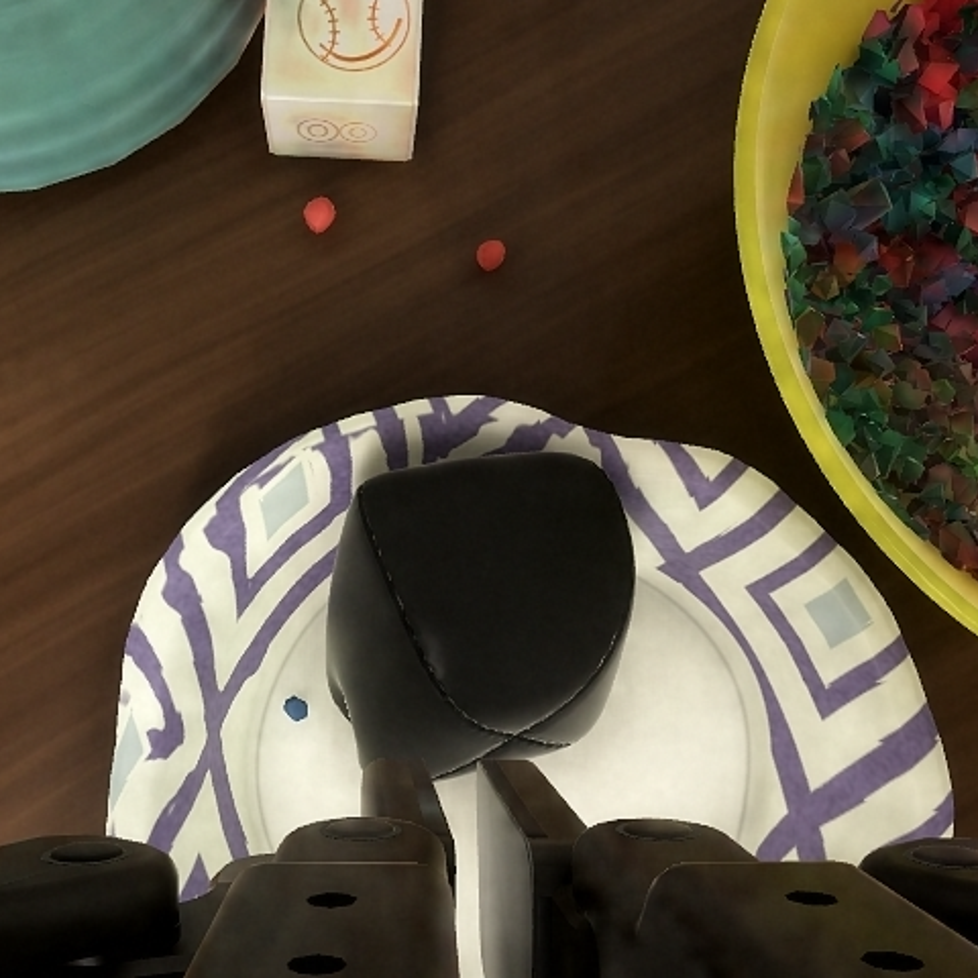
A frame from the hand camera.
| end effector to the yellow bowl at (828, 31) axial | 0.100 m. |
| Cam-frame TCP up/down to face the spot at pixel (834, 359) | Up. |
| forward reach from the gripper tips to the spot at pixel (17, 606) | 0.132 m. |
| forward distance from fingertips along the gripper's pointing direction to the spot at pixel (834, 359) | 0.107 m. |
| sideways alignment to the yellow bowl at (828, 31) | 0.075 m to the right. |
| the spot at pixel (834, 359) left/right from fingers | 0.078 m to the right. |
